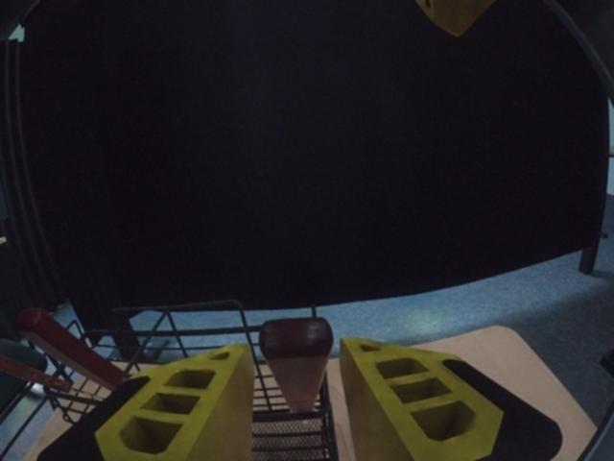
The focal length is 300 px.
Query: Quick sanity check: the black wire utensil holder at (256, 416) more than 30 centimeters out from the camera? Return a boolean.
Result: false
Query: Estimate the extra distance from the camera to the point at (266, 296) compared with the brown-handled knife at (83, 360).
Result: 113.4 centimeters
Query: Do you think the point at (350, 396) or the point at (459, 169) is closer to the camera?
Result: the point at (350, 396)
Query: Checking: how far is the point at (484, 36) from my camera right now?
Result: 86.5 centimeters
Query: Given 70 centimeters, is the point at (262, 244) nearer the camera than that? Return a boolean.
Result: false
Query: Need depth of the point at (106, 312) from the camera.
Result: 106.0 centimeters
